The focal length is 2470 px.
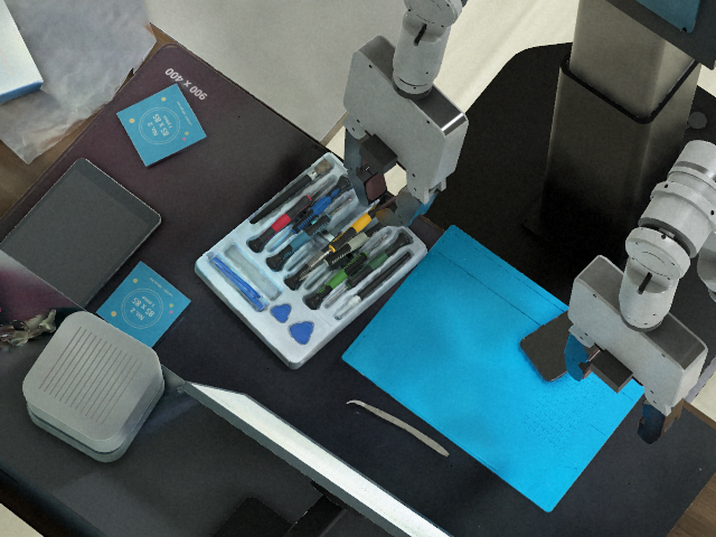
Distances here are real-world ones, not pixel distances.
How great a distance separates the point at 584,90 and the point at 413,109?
16.69 inches

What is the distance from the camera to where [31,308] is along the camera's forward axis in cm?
292.3

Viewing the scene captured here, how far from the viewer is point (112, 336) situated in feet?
9.266

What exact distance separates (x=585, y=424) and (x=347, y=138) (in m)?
0.456

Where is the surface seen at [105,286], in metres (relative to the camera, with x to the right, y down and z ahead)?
(-0.317, 0.023, 3.107)

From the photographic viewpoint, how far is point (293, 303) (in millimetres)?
3076

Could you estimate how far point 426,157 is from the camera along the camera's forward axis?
285.8 centimetres

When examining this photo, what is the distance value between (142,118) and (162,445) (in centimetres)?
52.0

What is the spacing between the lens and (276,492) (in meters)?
2.836

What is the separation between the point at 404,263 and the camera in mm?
3105

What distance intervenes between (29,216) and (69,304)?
24.9 cm

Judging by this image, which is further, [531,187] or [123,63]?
[531,187]

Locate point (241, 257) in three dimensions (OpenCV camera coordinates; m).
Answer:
(-0.147, -0.013, 3.108)

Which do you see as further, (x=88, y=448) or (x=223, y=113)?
(x=223, y=113)

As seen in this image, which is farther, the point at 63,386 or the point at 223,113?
the point at 223,113

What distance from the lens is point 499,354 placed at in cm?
306.5

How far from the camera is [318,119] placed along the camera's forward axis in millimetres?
3191
